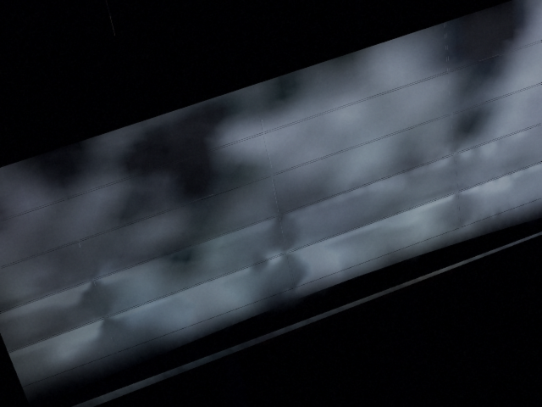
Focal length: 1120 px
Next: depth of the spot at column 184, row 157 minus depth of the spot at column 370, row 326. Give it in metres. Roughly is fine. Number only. -0.7
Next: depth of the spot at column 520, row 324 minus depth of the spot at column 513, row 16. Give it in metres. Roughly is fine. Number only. 0.7
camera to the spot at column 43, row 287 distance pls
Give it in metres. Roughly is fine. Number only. 2.2
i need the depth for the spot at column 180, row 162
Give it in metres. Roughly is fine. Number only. 2.2
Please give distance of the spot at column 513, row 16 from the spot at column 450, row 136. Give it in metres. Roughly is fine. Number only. 0.3
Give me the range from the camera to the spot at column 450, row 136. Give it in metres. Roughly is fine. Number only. 2.4
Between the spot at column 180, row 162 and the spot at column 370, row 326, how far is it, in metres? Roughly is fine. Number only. 0.9
